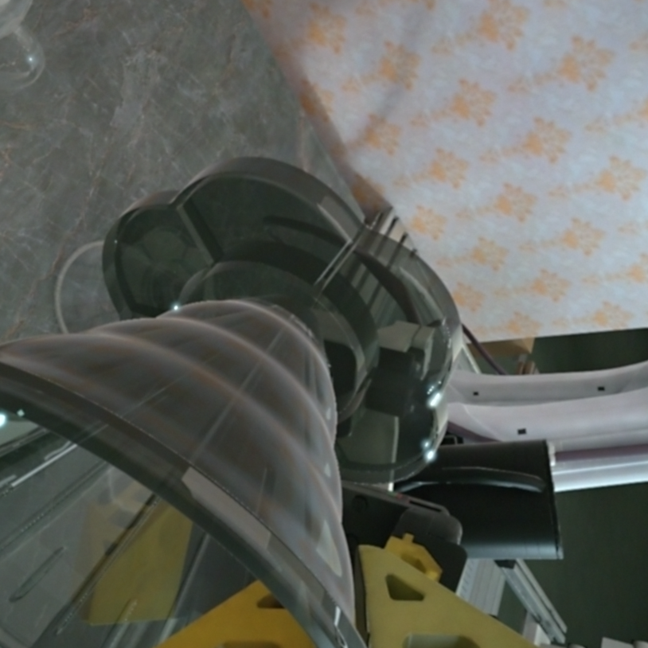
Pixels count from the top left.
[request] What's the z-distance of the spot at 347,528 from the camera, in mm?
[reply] 236 millimeters
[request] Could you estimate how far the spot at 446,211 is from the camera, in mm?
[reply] 848 millimeters
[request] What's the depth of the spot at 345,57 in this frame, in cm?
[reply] 74.5 centimeters
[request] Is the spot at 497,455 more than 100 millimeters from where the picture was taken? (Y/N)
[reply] Y
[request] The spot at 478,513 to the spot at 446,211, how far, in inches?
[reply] 24.1 inches
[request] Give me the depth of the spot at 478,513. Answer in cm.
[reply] 29.2 centimeters
